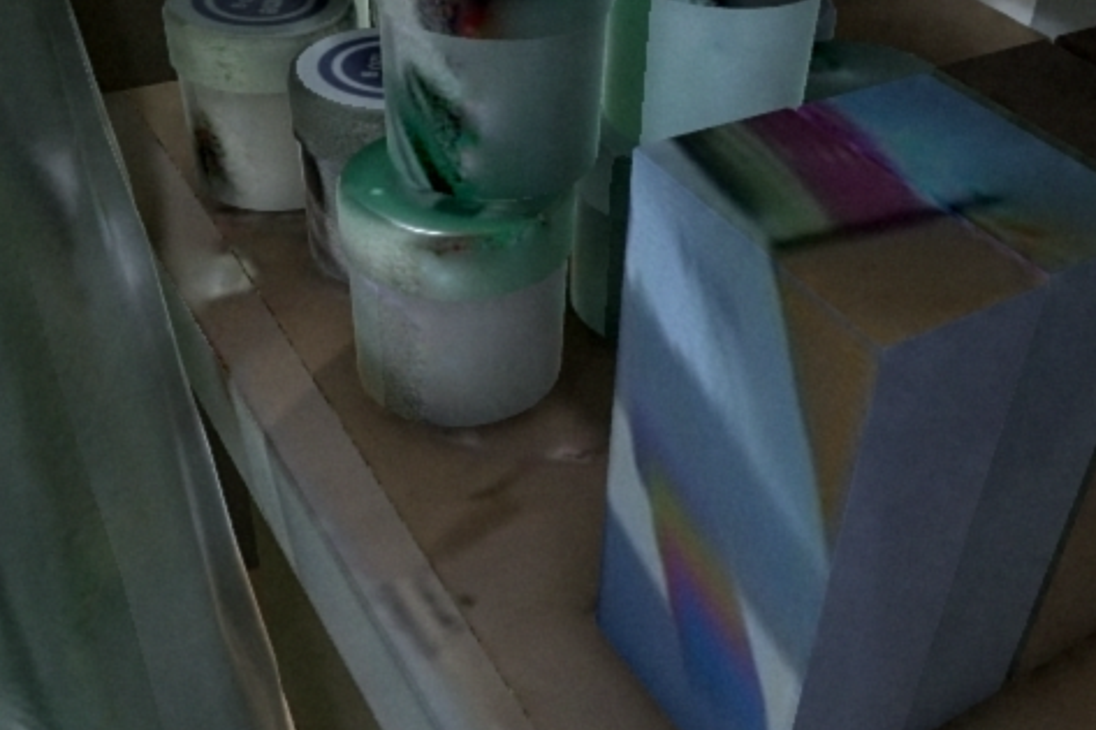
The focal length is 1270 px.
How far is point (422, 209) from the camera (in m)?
0.299
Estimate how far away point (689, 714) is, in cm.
25.5
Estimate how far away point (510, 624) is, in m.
0.282
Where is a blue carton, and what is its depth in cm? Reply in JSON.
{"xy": [839, 385], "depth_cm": 18.1}
